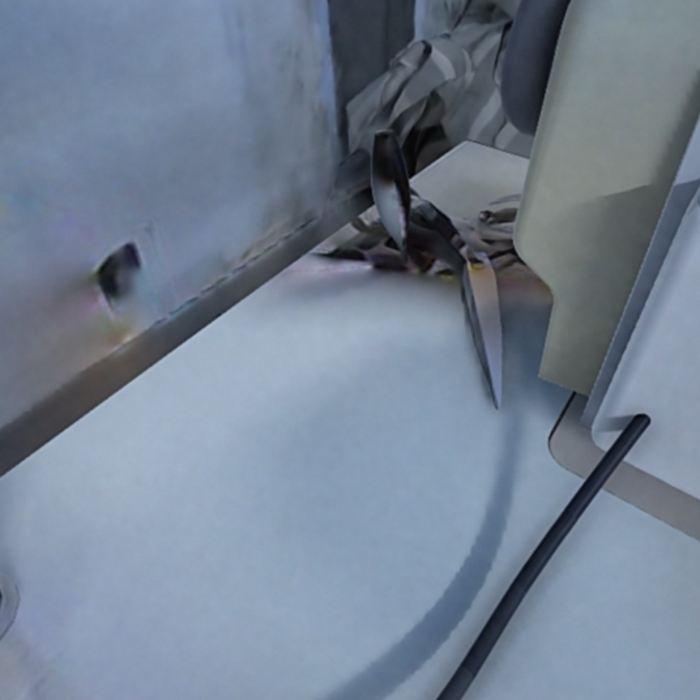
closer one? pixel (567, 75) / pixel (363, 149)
pixel (567, 75)
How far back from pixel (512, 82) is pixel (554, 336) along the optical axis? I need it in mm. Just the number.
51
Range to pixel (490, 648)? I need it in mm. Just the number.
201
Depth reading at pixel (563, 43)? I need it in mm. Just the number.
180
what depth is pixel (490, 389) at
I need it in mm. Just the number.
296
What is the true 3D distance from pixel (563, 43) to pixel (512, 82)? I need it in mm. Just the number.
36
